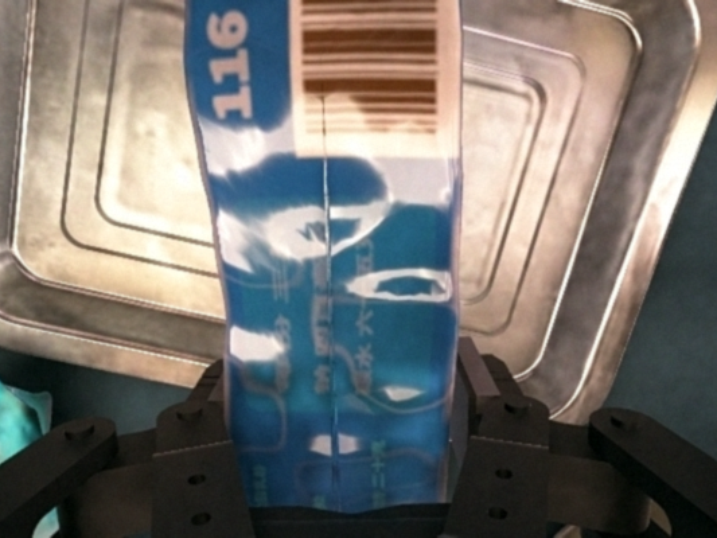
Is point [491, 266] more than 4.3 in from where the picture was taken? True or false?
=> true
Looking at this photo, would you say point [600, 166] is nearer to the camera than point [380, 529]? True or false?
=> false
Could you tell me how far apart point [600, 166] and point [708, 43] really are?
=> Point [600, 166] and point [708, 43] sit about 1.9 in from each other.
